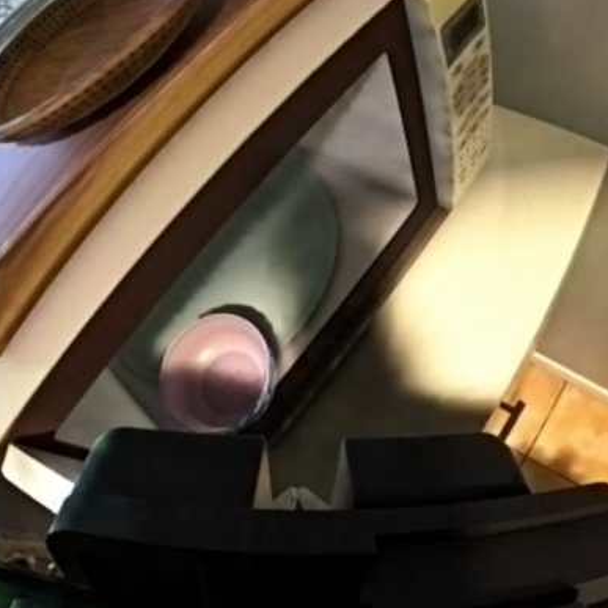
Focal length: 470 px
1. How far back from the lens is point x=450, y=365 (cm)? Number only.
48
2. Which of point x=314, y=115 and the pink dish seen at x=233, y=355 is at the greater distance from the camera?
pink dish seen at x=233, y=355
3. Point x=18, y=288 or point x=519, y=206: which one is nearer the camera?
point x=18, y=288
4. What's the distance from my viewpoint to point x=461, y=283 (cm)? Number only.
51
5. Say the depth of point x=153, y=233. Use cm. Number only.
26
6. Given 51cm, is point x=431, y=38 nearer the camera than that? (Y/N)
Y
